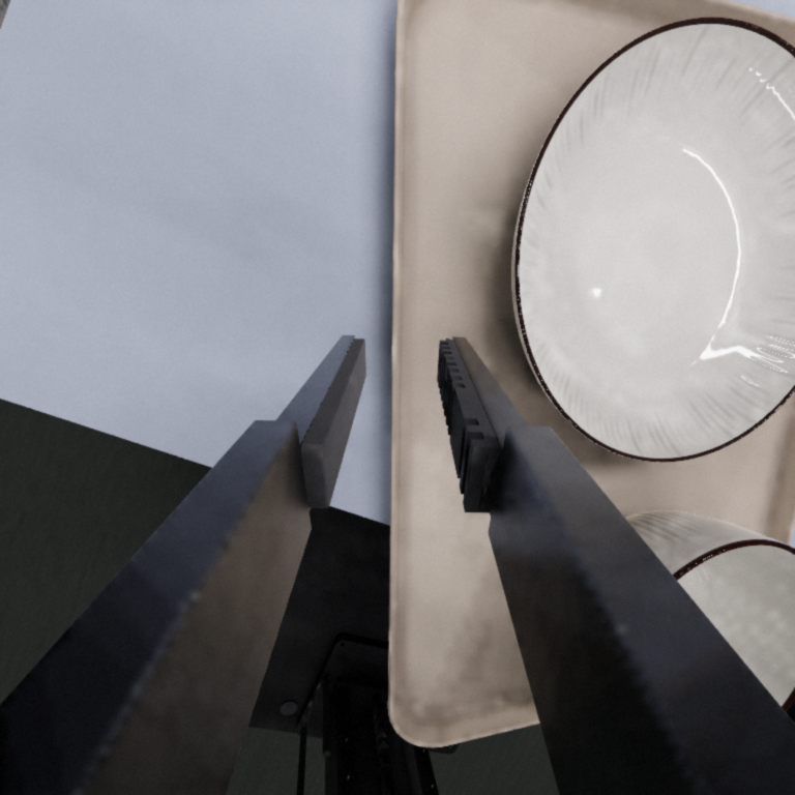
1. Check whether the end effector's approach axis comes within 1 in of pixel 536,348. Answer yes or no.
No.
2. How far forward is pixel 536,348, measured from the fingertips along where the gripper points in inches? Reply in plain English.
2 in in the pointing direction.
3. Which way is pixel 204,1, left or right of the gripper jaws? Reply in plain English.
Left, I think.
4. Would a 9 in advance of the TCP along its approach vector fall short of pixel 539,28? Answer yes or no.
No.
5. vertical offset of pixel 539,28 from the tool axis in the gripper frame in inches? Reply in plain English.
Offset is 4 in up.
6. Is the target, pixel 539,28, left or right of where the fingers are? Reply in plain English.
I'm going with right.
7. How much higher or lower than the tool line is pixel 204,1, as seen by the wrist camera in inches? Reply in plain English.
Go 4 in up.
